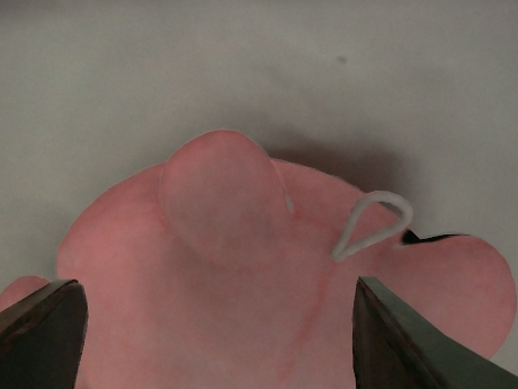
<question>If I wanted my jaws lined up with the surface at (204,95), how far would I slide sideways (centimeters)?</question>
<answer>left 0.8 cm</answer>
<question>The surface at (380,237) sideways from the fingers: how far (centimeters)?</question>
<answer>right 3.6 cm</answer>
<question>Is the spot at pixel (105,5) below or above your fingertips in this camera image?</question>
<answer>above</answer>
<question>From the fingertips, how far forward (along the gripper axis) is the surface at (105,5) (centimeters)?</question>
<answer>approximately 9.7 cm</answer>
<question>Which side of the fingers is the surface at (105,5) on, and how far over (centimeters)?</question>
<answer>left 3.6 cm</answer>
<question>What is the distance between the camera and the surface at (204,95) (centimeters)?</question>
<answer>approximately 22.3 cm</answer>
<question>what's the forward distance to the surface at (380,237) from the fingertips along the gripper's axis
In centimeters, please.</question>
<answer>approximately 1.7 cm</answer>
